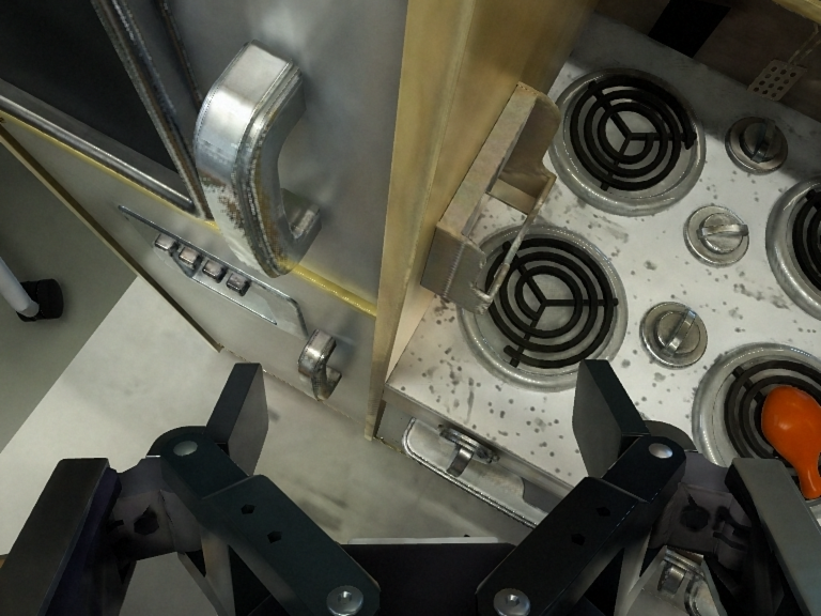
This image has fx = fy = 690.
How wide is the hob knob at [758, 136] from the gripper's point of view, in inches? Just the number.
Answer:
1.4
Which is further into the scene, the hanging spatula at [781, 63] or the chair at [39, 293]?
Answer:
chair
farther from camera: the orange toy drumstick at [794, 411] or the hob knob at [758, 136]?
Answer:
hob knob
